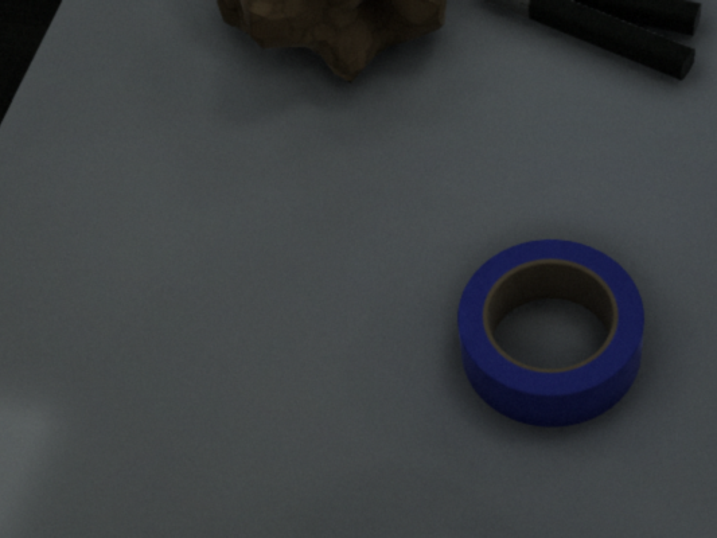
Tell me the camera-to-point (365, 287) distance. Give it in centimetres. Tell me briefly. I'd estimate 59.0 cm.
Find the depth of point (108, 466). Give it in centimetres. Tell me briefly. The camera is 55.9 cm from point (108, 466).
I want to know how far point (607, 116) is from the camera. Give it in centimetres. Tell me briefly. Estimated at 62.3 cm.
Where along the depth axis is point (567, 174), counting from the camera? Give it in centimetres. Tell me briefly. The camera is 60.9 cm from point (567, 174).
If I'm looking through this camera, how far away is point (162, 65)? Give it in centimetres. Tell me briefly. About 66.7 cm.
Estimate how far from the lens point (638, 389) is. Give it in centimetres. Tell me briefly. Somewhere near 55.2 cm.
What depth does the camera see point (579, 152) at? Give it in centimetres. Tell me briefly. Looks like 61.4 cm.
